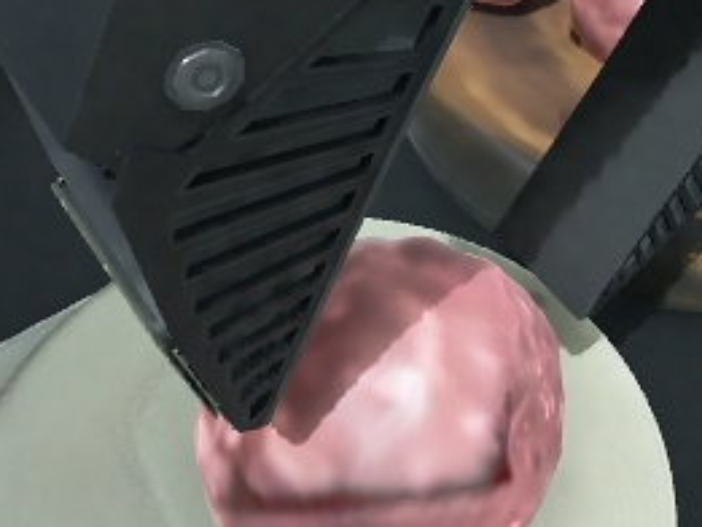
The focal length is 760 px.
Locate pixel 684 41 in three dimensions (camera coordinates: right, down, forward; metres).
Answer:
(0.057, -0.038, 0.120)

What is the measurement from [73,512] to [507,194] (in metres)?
0.143

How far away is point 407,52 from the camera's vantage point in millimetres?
67

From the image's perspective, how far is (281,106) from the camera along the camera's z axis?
6.4cm

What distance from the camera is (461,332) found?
118 millimetres

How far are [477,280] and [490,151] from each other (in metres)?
0.117

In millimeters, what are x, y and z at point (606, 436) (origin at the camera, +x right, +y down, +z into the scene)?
(58, 40, 163)

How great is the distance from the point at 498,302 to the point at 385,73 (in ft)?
0.211

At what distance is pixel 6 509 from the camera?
151mm

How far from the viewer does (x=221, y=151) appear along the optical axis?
6.3 centimetres

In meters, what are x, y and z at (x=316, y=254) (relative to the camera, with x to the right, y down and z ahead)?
(-0.003, -0.001, 0.079)

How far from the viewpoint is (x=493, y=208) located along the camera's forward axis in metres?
0.242

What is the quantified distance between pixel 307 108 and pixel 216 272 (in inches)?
0.67

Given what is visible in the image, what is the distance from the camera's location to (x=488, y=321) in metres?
0.120

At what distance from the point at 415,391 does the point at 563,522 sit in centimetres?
6.1

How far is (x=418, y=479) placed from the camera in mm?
112

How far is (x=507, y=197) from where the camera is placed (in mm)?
234
